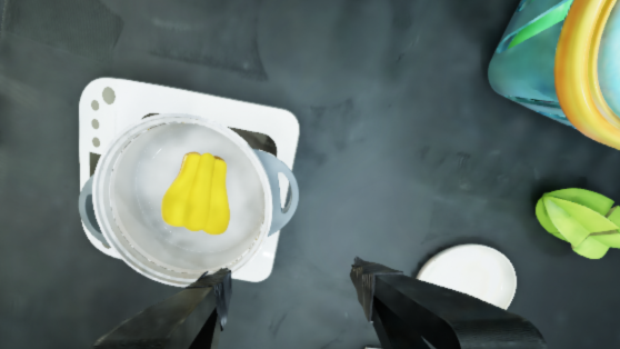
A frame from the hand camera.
The estimated depth of the green toy located at [567, 208] from the camera is 241 millimetres.
The move that takes the tool tip to the spot at pixel [37, 119], in its own frame, is 222 millimetres to the left, 61 millimetres up and 146 millimetres forward.
Measured left/right from the fingertips, the green toy located at [567, 208] sits 247 millimetres to the right.
To be in line with the spot at pixel [309, 230], the fingertips should slide 29 millimetres to the right.
From the fingertips, the distance to the spot at pixel [467, 281] comes to 245 millimetres.
Ignoring sideways offset, the spot at pixel [309, 230] is ahead of the fingertips along the gripper's axis by 126 millimetres.
